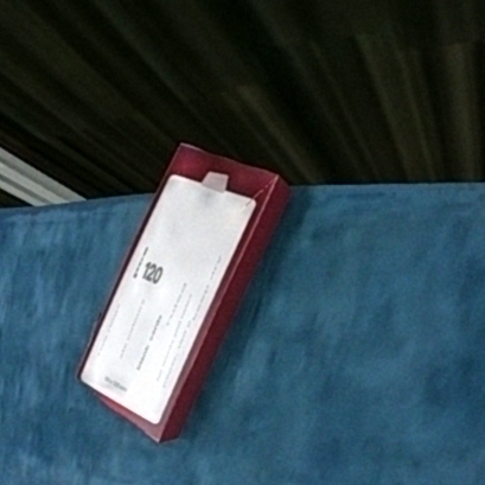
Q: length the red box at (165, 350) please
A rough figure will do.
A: approximately 13 centimetres
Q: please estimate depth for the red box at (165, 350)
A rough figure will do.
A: approximately 25 centimetres
